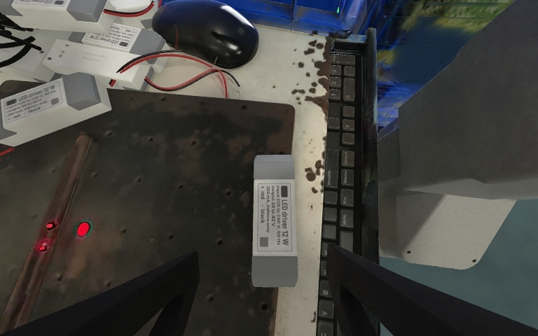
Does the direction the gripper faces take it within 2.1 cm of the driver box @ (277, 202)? yes
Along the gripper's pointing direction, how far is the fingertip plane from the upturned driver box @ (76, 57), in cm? Still 12.6 cm.
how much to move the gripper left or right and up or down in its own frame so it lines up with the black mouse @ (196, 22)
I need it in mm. Go 66 mm to the left and 152 mm up.
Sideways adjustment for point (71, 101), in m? That's 0.162 m to the left.
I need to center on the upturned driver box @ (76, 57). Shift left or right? Going by the photo, left.
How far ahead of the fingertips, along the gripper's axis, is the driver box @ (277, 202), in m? About 0.056 m, forward only.
